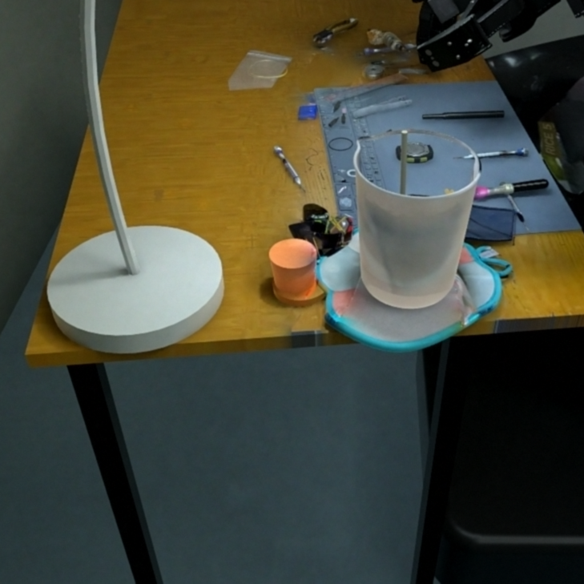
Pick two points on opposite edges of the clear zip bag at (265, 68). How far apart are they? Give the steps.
Real size ≈ 8.0 cm
Endpoints: (234, 70), (286, 67)
Apparent size = √((286 - 234)² + (70 - 67)²) = 52 px
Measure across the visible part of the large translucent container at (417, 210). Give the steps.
Real size ≈ 17.7 cm
Endpoints: (417, 129), (417, 308)
Apparent size = 308 - 129 = 179 px
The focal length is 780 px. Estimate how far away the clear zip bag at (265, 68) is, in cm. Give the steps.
Depth = focal length × real size / apparent size = 780 × 8.0 / 52 = 120.0 cm
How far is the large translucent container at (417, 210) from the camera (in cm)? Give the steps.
Depth = focal length × real size / apparent size = 780 × 17.7 / 179 = 77.1 cm
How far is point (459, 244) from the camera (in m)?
0.751
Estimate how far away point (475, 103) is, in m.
1.146
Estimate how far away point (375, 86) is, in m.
1.167
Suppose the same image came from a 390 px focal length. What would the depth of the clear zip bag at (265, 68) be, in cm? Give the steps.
Depth = focal length × real size / apparent size = 390 × 8.0 / 52 = 60.0 cm
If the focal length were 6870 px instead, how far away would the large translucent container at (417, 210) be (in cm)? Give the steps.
Depth = focal length × real size / apparent size = 6870 × 17.7 / 179 = 679.3 cm
